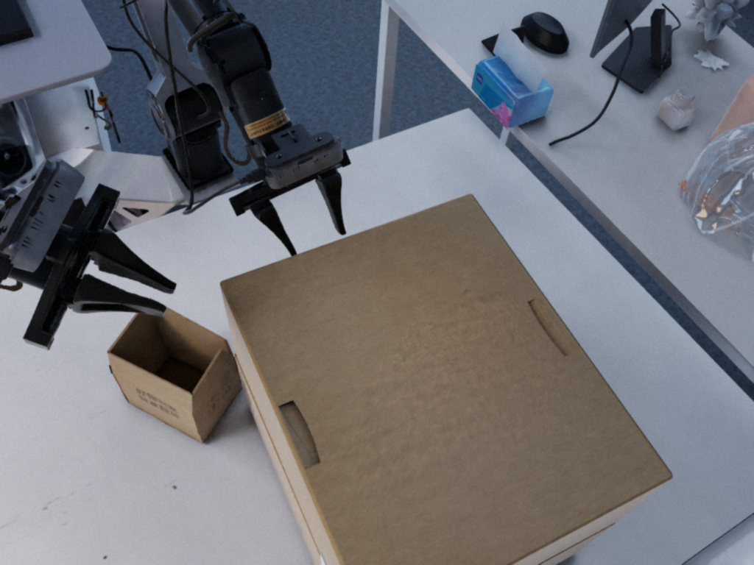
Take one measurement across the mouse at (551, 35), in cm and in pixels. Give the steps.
Physical size ≈ 10.8 cm
Edges: (523, 17), (568, 47)
Apparent size = √((568 - 523)² + (47 - 17)²) = 54 px
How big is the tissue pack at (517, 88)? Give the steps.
Physical size ≈ 13.4 cm
Edges: (490, 57), (541, 116)
Apparent size = √((541 - 490)² + (116 - 57)²) = 78 px
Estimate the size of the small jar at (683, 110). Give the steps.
Physical size ≈ 5.7 cm
Edges: (668, 96), (692, 119)
Apparent size = √((692 - 668)² + (119 - 96)²) = 33 px
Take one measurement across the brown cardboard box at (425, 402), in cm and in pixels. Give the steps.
Physical size ≈ 28.9 cm
Edges: (282, 462), (577, 341)
Apparent size = √((577 - 282)² + (462 - 341)²) = 319 px
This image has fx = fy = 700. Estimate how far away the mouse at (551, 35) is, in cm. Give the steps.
Distance = focal length · physical size / apparent size = 700 · 10.8 / 54 = 140.0 cm
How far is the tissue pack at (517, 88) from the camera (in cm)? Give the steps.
Distance = focal length · physical size / apparent size = 700 · 13.4 / 78 = 120.3 cm
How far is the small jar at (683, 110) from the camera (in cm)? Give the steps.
Distance = focal length · physical size / apparent size = 700 · 5.7 / 33 = 120.9 cm
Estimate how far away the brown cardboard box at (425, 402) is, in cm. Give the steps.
Distance = focal length · physical size / apparent size = 700 · 28.9 / 319 = 63.4 cm
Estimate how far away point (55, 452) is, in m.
0.85
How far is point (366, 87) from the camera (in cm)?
231.3
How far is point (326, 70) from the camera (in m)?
2.35
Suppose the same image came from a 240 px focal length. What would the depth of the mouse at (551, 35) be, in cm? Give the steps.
Distance = focal length · physical size / apparent size = 240 · 10.8 / 54 = 48.0 cm
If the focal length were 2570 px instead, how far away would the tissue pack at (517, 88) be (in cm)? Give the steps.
Distance = focal length · physical size / apparent size = 2570 · 13.4 / 78 = 441.5 cm
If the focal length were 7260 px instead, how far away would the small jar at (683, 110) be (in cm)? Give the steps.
Distance = focal length · physical size / apparent size = 7260 · 5.7 / 33 = 1254.0 cm
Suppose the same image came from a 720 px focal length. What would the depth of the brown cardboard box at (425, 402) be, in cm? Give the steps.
Distance = focal length · physical size / apparent size = 720 · 28.9 / 319 = 65.2 cm
